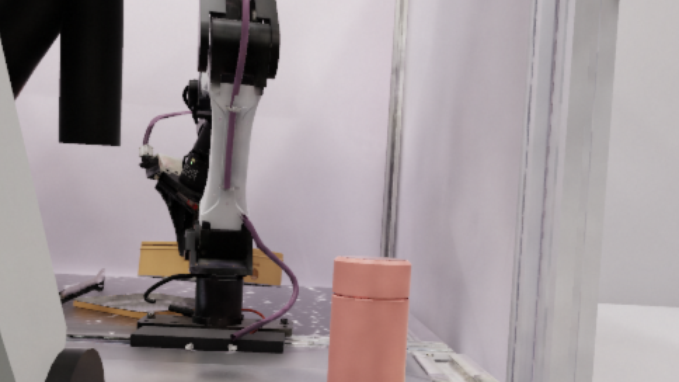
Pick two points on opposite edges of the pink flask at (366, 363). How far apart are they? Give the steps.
Real span ≈ 6.0 cm
Endpoints: (328, 362), (405, 366)
Span in pixels = √((405 − 328)² + (366 − 362)²) = 77 px
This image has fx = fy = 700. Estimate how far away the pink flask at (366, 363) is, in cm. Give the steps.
Distance from the camera = focal length × real span / span in pixels = 700 × 6.0 / 77 = 54.5 cm
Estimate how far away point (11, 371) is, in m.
0.203
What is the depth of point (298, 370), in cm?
75.1
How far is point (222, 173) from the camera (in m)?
0.870
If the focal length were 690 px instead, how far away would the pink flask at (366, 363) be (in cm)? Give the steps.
Distance from the camera = focal length × real span / span in pixels = 690 × 6.0 / 77 = 53.8 cm
